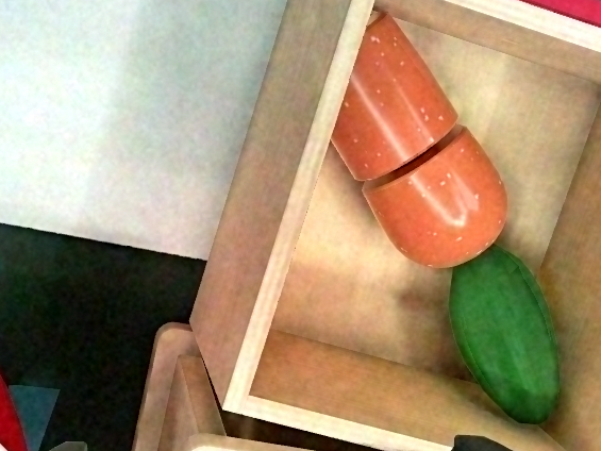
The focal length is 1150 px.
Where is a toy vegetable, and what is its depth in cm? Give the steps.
Location: (508, 315)
Edge pixels: (401, 253), (505, 189)
Size in pixels = sqrt((505 - 401)**2 + (253 - 189)**2) = 122 px
Actual size ~ 3.6 cm
Distance = focal length * actual size / size in pixels = 1150 * 3.6 / 122 = 33.9 cm
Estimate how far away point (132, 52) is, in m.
0.354
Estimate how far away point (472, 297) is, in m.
0.348
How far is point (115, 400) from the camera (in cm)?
38.8
